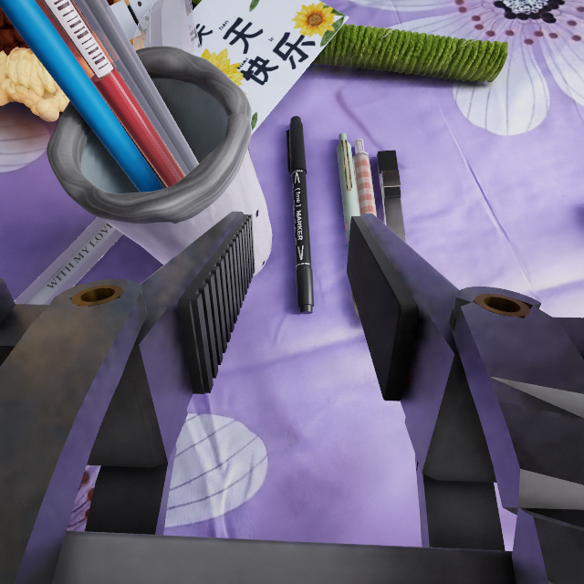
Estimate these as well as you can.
1. which one is more distant the black marker pen near 297,149 or the blue pen near 28,26
[1] the blue pen [2] the black marker pen
[2]
2. Okay, how far behind the translucent grey pen near 141,84 does the pink checked pen near 365,186 sit?
[1] 174 mm [2] 82 mm
[2]
3. Which of these two is further from the camera: the red gel pen near 164,161, the silver utility knife near 388,187?
[1] the silver utility knife [2] the red gel pen
[1]
4. Depth estimate for the point at 177,397, please.
[1] 20 mm [2] 32 mm [3] 54 mm
[3]
5. Please determine how far apart the point at 82,77 and the black marker pen near 297,149 are.
[1] 206 mm [2] 130 mm [3] 329 mm
[2]
6. What depth would a depth sensor at the camera report for the point at 82,77?
[1] 112 mm [2] 68 mm
[1]
7. So how far away from us is the point at 371,383 in this picture?
[1] 88 mm [2] 178 mm [3] 125 mm [4] 62 mm
[2]
